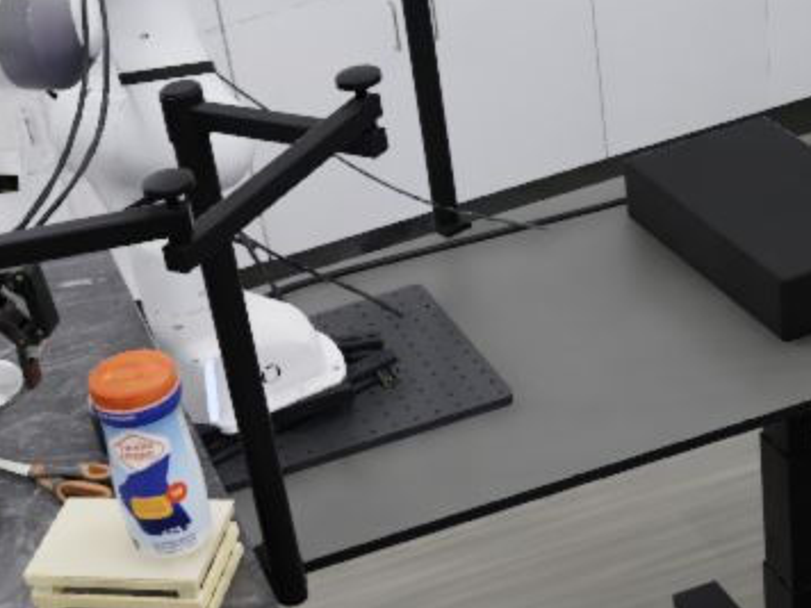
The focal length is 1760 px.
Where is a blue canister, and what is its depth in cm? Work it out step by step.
Pixel: (151, 488)
Opposite edges: (114, 485), (200, 463)
Apparent size = √((200 - 114)² + (485 - 463)²) = 89 px
Real size ≈ 7.4 cm
Depth = focal length × real size / apparent size = 1760 × 7.4 / 89 = 146.3 cm
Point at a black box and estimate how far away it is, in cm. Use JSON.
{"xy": [796, 208], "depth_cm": 204.1}
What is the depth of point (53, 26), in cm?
130.3
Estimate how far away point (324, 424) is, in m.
1.998
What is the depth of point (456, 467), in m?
1.894
